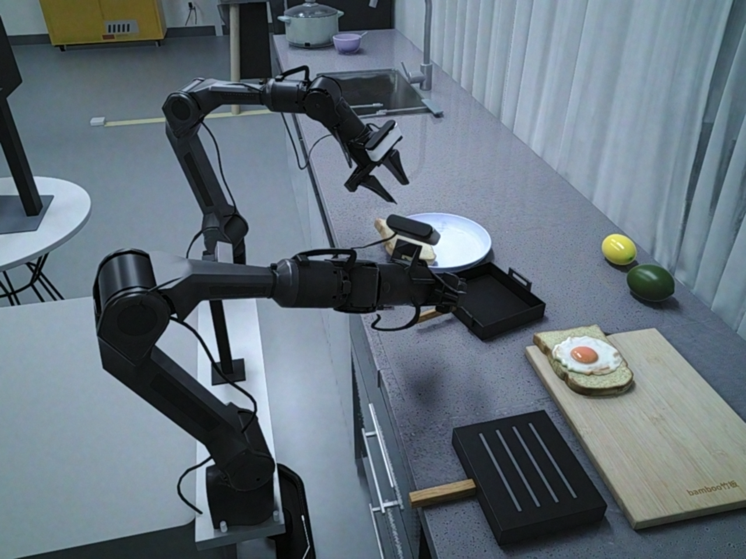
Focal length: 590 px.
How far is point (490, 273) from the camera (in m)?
1.147
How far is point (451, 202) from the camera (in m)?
1.414
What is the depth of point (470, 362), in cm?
94.8
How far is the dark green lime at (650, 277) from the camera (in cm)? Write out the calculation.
Physical size ≈ 6.6 cm
Edges: (650, 264), (650, 301)
Apparent size = 301 - 264 = 37 px
Distance from the camera = focal length × physical size / apparent size = 590 × 6.6 / 37 = 105.2 cm
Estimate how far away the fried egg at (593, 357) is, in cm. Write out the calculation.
Physical size ≈ 9.9 cm
Edges: (554, 348), (620, 363)
Apparent size = √((620 - 554)² + (363 - 348)²) = 68 px
Distance from the camera = focal length × physical size / apparent size = 590 × 9.9 / 68 = 85.9 cm
